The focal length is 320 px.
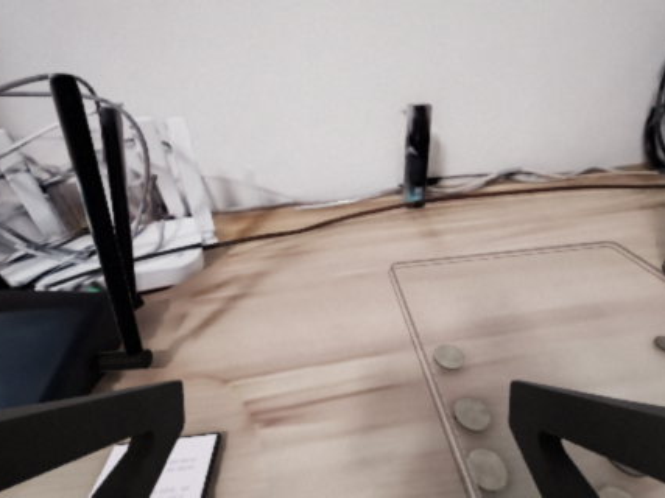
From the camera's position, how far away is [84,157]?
21.7cm

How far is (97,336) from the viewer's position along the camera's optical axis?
0.282m

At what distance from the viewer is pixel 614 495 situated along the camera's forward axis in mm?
174

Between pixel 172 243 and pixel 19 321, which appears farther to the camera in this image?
pixel 172 243

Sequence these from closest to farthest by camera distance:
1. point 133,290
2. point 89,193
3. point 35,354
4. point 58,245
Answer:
point 89,193 < point 35,354 < point 133,290 < point 58,245

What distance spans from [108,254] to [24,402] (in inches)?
4.49

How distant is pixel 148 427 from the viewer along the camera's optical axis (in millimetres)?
80

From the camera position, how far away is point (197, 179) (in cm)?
41.3

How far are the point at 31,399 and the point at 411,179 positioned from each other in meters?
0.472

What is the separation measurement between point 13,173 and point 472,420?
56.1 cm

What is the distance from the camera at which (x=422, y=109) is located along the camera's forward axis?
44.3cm

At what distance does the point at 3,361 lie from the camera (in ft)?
0.832

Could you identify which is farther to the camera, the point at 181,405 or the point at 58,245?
the point at 58,245

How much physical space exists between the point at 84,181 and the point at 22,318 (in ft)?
0.481

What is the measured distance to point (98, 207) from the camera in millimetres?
229

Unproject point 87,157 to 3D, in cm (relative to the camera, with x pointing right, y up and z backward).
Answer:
(-15.6, 5.9, -21.7)

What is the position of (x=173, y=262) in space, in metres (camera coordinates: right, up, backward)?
(-0.180, -0.015, -0.382)
